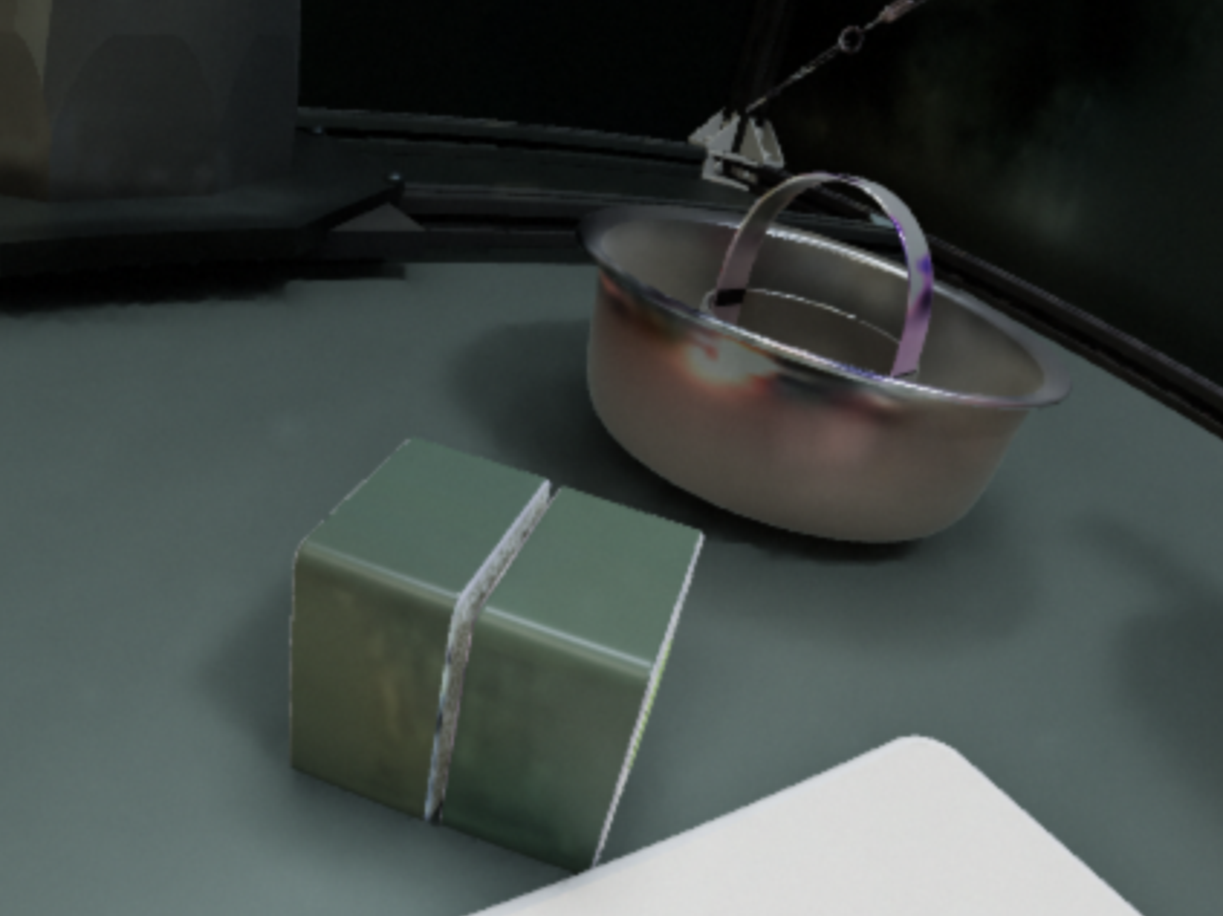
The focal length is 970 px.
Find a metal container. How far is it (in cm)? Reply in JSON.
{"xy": [834, 420], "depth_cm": 18.3}
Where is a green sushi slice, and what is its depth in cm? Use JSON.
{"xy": [516, 761], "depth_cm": 11.2}
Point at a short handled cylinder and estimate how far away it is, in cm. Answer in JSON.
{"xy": [796, 316], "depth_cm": 25.6}
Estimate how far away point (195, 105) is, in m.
0.246
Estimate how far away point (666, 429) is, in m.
0.198
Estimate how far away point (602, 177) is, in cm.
54.1
